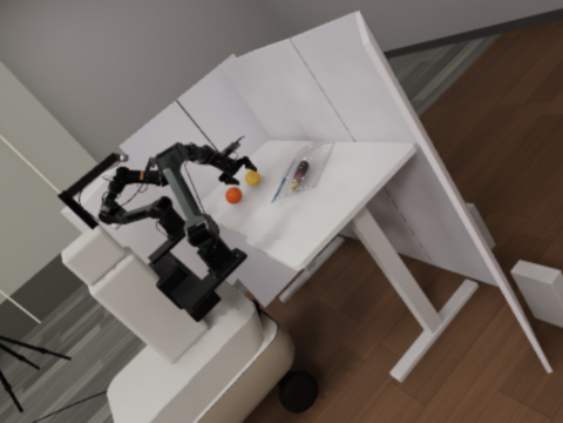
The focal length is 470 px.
<question>In this picture, how far from the camera is the clear zip bag located at [309, 175]? Reply in plain English.</question>
<answer>Looks like 1.74 metres.</answer>
<question>How far into the scene is the point at [304, 388], counting from the camera? Reply in plain English.</question>
<answer>Close to 1.93 metres.</answer>
<question>How far back from the lens is the point at [520, 253]? Reply in plain English.</question>
<answer>The point at [520, 253] sits about 1.93 metres away.</answer>
<question>Check whether the distance from the camera to the point at [534, 288] is below 3 metres. Write 1 for yes and 0 for no.</question>
<answer>1</answer>
<question>In three-dimensional space, how far apart are the clear zip bag located at [309, 175] and the point at [534, 288]? Reply in plain English.</question>
<answer>About 0.86 metres apart.</answer>
